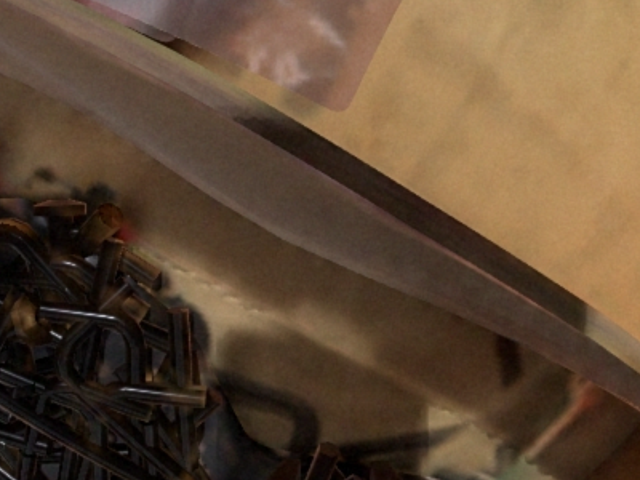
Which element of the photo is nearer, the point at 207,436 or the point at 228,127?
the point at 228,127

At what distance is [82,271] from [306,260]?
0.141 feet

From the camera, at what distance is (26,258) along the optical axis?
4.35 inches

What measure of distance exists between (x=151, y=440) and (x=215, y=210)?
48mm

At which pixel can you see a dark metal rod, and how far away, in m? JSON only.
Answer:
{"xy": [322, 466], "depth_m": 0.111}

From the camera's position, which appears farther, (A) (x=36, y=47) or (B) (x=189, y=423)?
(B) (x=189, y=423)

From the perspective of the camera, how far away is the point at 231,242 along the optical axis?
0.12m

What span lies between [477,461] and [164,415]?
0.07 m

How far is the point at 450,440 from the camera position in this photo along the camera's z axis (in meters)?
0.12

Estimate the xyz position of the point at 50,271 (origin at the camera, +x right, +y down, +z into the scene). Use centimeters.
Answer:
(-5.2, 0.5, 11.1)

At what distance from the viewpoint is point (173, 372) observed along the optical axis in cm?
11.8

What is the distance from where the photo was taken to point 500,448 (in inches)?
4.89

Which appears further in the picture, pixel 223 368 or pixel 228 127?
pixel 223 368

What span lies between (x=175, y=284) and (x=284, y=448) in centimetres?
4.3

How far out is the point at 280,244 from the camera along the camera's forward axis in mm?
116

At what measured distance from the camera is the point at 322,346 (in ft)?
0.40

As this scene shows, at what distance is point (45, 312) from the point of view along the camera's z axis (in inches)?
4.34

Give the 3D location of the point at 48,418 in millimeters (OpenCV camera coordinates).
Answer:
(-55, 35, 113)
